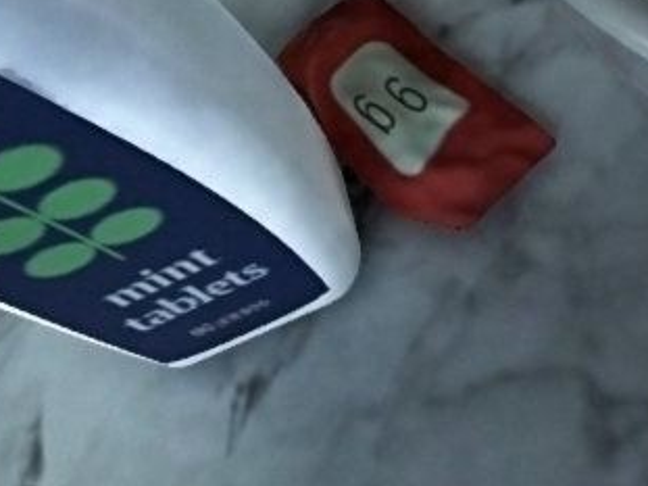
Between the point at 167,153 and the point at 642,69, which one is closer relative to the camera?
the point at 642,69

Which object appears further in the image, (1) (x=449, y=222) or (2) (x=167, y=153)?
(1) (x=449, y=222)

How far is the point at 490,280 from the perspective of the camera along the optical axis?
17.4 centimetres

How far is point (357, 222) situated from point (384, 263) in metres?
0.014

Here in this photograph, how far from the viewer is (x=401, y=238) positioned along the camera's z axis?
0.188m

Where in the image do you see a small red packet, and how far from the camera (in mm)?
[411,96], 192 mm

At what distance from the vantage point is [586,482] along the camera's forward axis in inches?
5.94

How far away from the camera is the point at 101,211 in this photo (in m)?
0.135

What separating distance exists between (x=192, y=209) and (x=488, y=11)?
10.3 centimetres

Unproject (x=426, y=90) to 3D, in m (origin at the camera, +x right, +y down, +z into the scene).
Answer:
(0.024, -0.036, 0.191)

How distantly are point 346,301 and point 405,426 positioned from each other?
0.031 m

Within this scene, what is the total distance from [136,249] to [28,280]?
19 mm

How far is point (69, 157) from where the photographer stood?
121mm

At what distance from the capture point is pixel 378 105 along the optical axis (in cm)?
19.4

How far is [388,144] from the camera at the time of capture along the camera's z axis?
18.9 cm

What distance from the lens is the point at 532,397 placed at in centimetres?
16.1

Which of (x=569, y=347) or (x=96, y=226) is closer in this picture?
(x=96, y=226)

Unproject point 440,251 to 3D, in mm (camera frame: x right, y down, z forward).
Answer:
(26, 2, 182)
